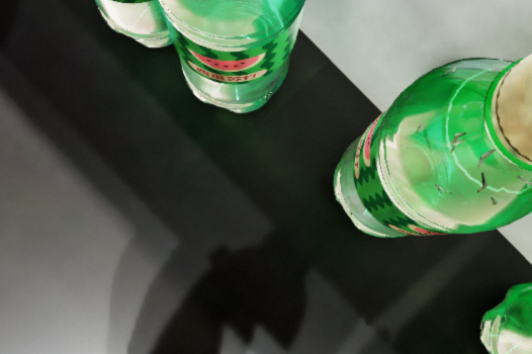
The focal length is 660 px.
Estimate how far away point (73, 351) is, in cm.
38.5
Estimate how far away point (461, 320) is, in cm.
39.2
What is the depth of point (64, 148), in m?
0.395
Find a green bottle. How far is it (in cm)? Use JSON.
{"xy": [459, 159], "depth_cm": 19.9}
